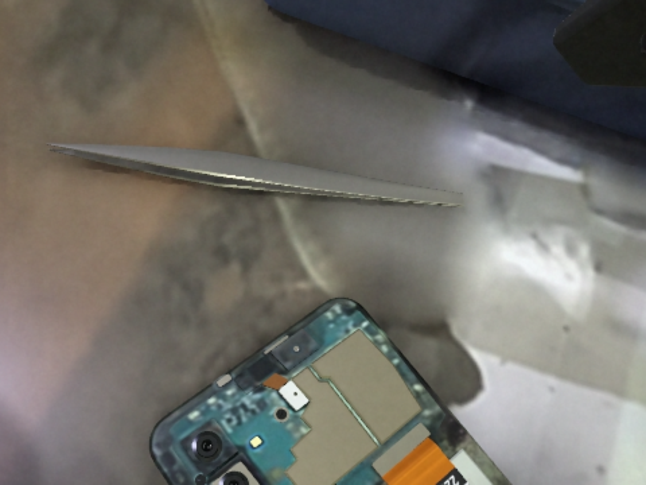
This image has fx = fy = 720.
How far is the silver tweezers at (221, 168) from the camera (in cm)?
23.3
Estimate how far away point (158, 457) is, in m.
0.19
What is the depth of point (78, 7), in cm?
26.2
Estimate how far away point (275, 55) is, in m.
0.26
